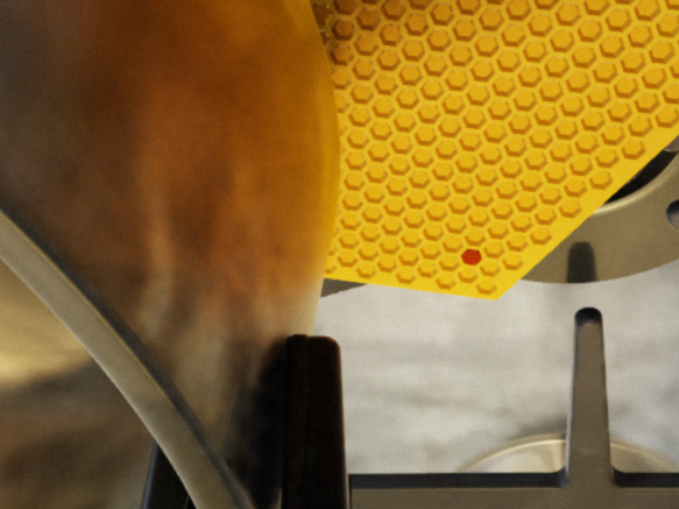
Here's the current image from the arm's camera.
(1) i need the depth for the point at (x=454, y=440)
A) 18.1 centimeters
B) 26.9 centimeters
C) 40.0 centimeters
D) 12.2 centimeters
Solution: C)
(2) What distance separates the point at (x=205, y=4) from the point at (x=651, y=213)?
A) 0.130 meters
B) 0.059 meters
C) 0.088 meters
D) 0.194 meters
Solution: D)
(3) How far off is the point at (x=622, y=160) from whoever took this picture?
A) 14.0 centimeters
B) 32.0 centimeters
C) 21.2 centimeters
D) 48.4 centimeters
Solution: C)
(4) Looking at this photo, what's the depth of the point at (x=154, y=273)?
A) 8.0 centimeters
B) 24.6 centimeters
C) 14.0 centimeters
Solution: A)
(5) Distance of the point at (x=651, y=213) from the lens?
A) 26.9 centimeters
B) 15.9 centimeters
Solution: A)
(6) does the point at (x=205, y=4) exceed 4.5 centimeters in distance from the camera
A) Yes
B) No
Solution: A)
